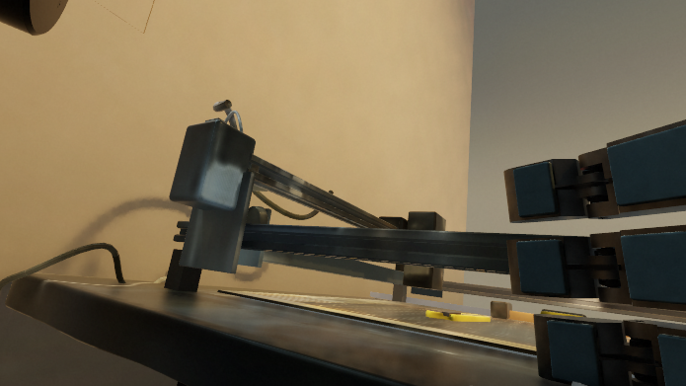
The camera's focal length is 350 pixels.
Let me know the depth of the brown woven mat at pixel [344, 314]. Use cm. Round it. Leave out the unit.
26
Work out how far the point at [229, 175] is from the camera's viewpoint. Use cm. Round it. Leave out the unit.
28
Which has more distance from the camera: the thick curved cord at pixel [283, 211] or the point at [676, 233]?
thick curved cord at pixel [283, 211]
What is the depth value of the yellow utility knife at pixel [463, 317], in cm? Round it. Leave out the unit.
36
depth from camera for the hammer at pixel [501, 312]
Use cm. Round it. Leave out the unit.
53
